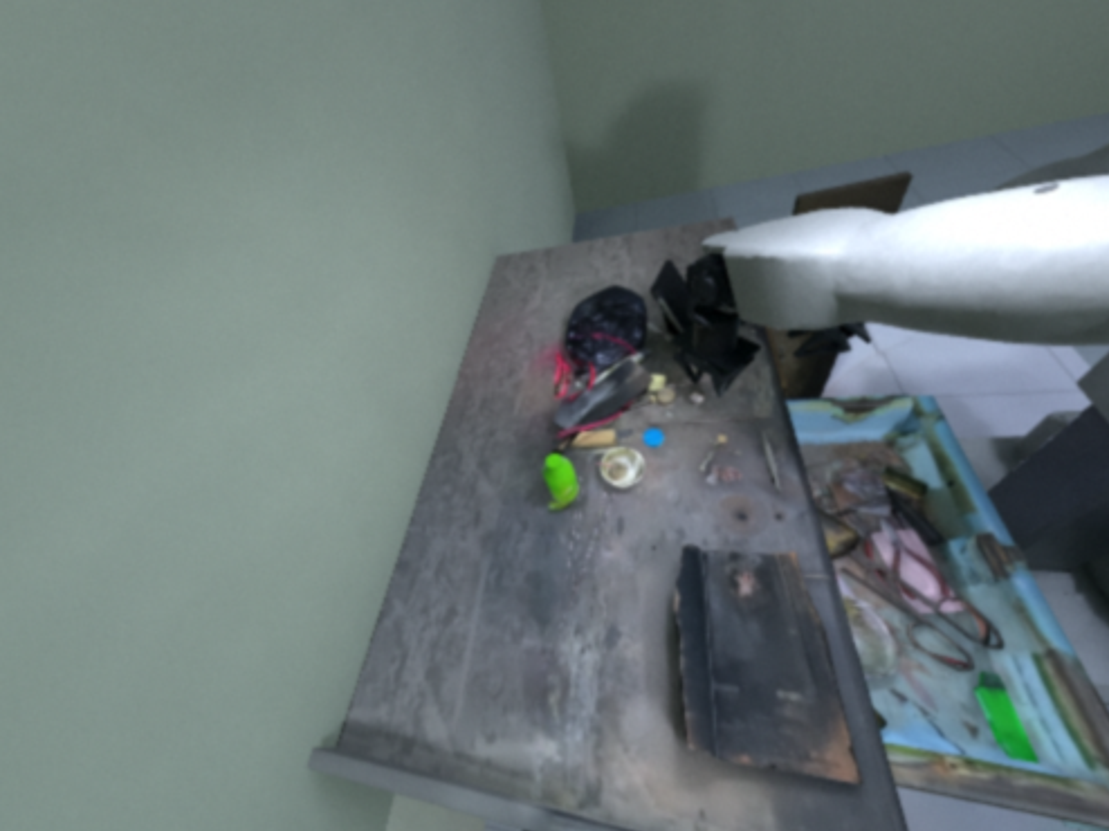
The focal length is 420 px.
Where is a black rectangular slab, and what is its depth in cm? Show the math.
Location: (793, 710)
Opposite edges: (680, 672), (832, 658)
Apparent span = √((832 - 680)² + (672 - 658)²) = 153 px
Physical span ≈ 16.7 cm
Distance = focal length × physical span / apparent span = 420 × 16.7 / 153 = 45.8 cm
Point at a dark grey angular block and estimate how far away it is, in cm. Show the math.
Location: (611, 396)
Opposite edges: (558, 426), (646, 370)
Apparent span = √((646 - 558)² + (426 - 370)²) = 104 px
Physical span ≈ 19.2 cm
Distance = focal length × physical span / apparent span = 420 × 19.2 / 104 = 77.5 cm
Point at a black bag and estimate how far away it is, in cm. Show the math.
Location: (627, 317)
Opposite edges: (563, 347), (646, 306)
Apparent span = √((646 - 563)² + (347 - 306)²) = 93 px
Physical span ≈ 18.8 cm
Distance = focal length × physical span / apparent span = 420 × 18.8 / 93 = 84.9 cm
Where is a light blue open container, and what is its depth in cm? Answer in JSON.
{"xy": [1000, 585], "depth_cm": 49.6}
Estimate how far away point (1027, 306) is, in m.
0.267
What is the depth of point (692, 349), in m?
0.620
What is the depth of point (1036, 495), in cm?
71.7
